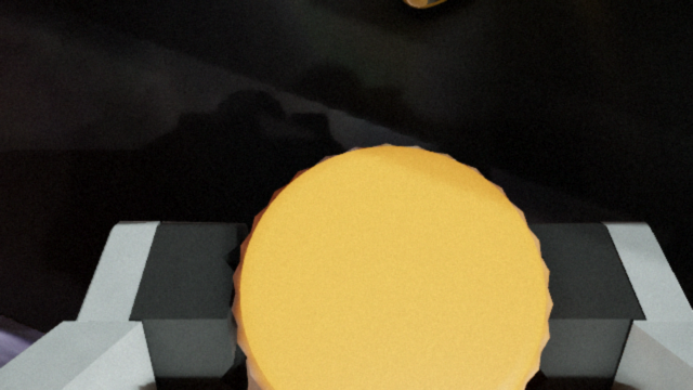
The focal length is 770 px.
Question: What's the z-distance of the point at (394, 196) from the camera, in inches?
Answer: 2.9 in

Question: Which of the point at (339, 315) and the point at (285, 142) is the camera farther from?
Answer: the point at (285, 142)

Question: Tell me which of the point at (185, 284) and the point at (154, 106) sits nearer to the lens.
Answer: the point at (185, 284)

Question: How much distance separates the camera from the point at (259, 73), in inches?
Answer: 13.7 in

